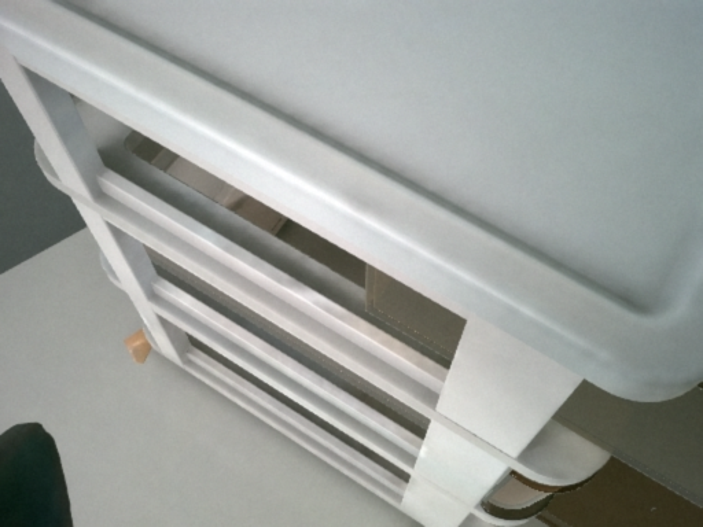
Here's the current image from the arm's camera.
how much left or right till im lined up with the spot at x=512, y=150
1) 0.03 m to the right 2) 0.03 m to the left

1)

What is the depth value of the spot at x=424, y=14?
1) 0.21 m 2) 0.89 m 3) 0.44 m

1)

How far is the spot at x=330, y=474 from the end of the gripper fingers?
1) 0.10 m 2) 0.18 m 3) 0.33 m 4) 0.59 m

3)

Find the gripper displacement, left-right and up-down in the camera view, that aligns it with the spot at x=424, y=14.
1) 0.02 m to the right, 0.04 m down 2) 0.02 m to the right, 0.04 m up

2)

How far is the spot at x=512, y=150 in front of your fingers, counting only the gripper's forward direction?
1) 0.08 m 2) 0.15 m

1)

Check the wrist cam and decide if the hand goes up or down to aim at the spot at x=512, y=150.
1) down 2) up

2)

